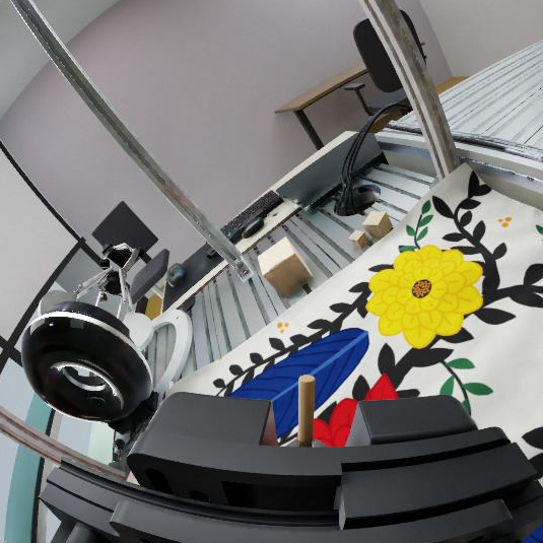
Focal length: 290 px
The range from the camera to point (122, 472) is 0.395 metres.
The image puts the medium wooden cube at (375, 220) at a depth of 0.406 metres.
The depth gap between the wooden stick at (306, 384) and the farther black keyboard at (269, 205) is 0.594 metres.
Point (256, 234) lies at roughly 0.687 metres from the camera.
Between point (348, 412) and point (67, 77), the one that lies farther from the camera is point (67, 77).
